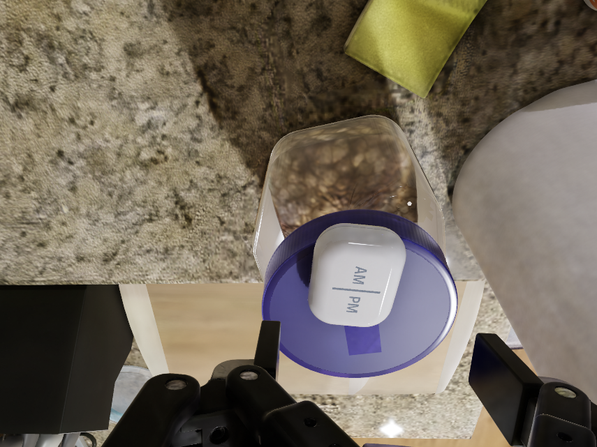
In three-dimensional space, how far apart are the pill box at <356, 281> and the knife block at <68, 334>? 41.7cm
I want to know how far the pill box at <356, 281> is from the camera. 21.1cm
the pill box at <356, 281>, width 4.4cm
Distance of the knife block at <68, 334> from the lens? 49.7cm
